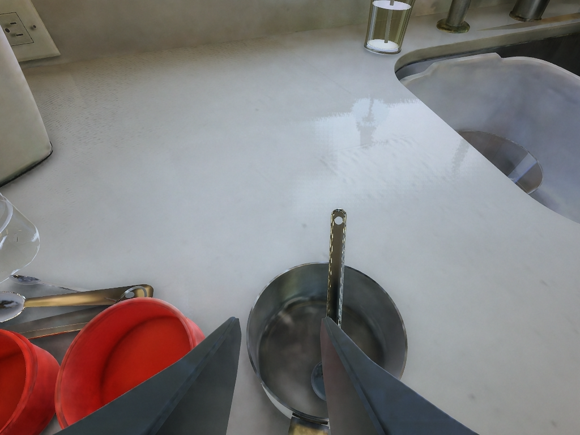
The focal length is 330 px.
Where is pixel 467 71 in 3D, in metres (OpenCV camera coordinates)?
(0.289, -0.238, 0.536)

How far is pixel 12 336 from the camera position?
0.180 m

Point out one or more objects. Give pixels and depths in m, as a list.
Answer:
- soap dispenser [387,13]: 0.458 m
- metal measuring spoons [7,303]: 0.234 m

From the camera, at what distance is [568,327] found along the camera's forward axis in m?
0.225

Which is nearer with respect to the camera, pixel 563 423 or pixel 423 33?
pixel 563 423

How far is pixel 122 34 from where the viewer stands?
48.6cm

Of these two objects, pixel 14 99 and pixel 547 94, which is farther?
pixel 547 94

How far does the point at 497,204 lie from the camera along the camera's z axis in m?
0.300

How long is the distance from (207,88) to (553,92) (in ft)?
1.843

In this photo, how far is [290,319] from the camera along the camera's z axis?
0.747 feet

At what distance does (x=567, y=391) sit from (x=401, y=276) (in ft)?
0.378

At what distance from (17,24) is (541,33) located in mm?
823

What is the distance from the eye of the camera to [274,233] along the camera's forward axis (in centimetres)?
27.8

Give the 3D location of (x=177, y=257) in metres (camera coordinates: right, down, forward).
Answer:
(-0.090, 0.032, 0.263)

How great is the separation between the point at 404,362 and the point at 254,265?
0.130 m

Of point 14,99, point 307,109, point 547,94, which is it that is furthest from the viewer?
point 547,94

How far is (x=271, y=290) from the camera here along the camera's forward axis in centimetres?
20.3

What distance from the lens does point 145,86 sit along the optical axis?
444 millimetres
